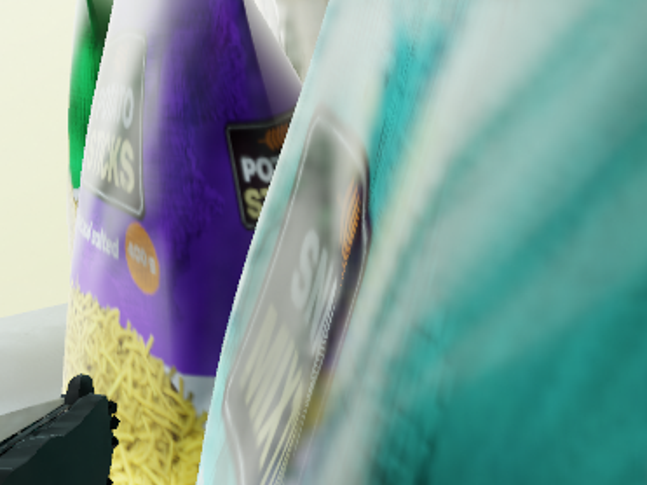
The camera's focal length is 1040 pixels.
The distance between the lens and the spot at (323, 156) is 15.9cm.
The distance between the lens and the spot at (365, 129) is 13.6cm.
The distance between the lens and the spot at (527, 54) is 6.5cm.
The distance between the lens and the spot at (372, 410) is 8.6cm.
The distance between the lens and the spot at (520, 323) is 6.5cm.
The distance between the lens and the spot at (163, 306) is 31.7cm.
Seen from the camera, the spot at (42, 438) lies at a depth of 8.7cm.
